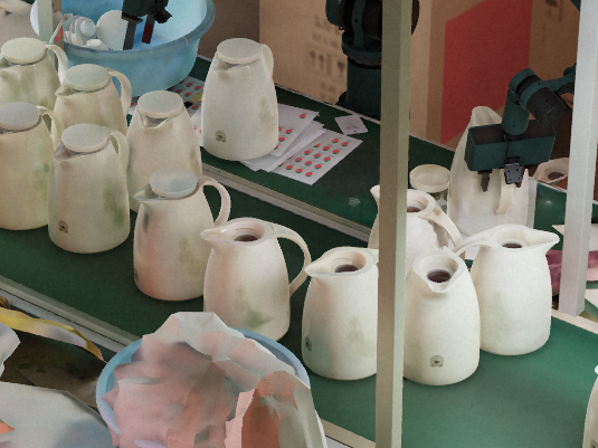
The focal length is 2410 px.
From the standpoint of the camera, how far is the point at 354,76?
483.4 centimetres

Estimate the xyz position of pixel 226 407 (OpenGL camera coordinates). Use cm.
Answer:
(-11.1, -28.1, -370.1)

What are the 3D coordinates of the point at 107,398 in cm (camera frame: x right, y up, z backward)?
(-30.2, -27.5, -381.4)

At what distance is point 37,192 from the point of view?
4.439m

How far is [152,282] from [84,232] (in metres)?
0.192

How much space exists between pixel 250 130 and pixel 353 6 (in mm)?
339

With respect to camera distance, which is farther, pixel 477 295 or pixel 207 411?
pixel 477 295

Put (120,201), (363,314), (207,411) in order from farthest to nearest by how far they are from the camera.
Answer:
(120,201), (363,314), (207,411)

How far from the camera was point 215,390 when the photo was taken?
371.5 cm

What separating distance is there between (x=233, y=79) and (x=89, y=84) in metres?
0.277

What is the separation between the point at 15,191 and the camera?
4.427 meters

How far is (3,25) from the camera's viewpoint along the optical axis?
513.4 centimetres

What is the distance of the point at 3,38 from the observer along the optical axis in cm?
508.4

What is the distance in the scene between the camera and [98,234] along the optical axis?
4.388 m

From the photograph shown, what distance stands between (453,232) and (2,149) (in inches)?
33.60

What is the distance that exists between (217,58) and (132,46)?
28.4 cm

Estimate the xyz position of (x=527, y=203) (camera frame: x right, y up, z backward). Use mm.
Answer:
(423, 37, -4467)

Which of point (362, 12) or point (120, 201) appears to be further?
point (362, 12)

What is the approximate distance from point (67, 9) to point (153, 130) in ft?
2.305

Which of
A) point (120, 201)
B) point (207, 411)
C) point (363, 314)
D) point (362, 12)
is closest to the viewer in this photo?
point (207, 411)

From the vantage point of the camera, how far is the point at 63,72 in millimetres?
4748

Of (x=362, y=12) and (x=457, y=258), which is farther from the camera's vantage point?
(x=362, y=12)

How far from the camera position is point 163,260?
13.905 feet
